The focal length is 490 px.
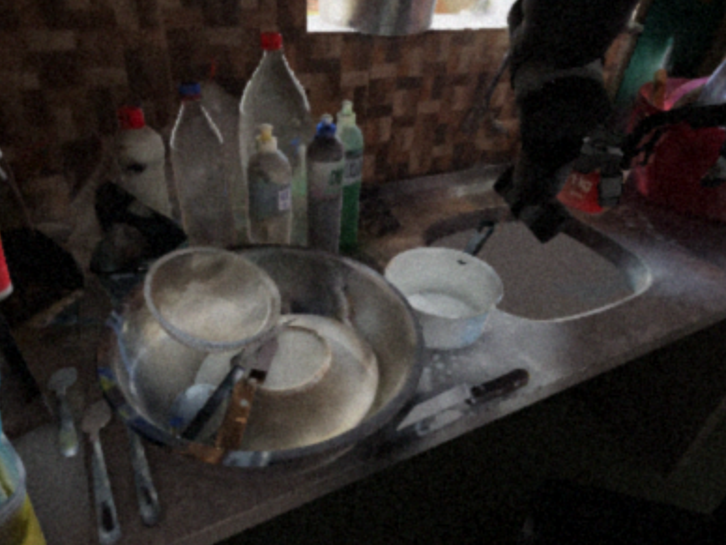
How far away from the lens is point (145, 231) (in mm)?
653

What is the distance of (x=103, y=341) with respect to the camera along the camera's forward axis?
1.683 feet

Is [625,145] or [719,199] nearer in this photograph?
[625,145]

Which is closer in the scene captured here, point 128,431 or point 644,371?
point 128,431

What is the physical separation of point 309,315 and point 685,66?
1172 mm

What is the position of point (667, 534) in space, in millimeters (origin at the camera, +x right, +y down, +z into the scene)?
(616, 528, 990)

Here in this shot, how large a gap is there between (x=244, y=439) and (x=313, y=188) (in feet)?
1.218

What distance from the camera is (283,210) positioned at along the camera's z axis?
0.690 m

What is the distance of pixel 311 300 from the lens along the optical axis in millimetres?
716

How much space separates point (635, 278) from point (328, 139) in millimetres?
637

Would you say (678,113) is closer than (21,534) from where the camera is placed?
No

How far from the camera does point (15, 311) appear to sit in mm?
654

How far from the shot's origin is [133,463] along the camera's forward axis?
0.518 meters

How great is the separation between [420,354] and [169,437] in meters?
0.264

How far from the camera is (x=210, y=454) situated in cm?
41.9

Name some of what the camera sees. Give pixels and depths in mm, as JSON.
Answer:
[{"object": "sink basin", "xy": [579, 229], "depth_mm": 1041}, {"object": "bowl", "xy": [210, 304], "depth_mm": 639}, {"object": "small spoon", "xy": [55, 381], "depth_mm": 602}, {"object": "white round container", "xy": [440, 274], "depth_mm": 789}]

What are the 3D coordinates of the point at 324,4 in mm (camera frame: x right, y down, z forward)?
(-65, -461, 838)

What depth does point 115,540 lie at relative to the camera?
46.3 cm
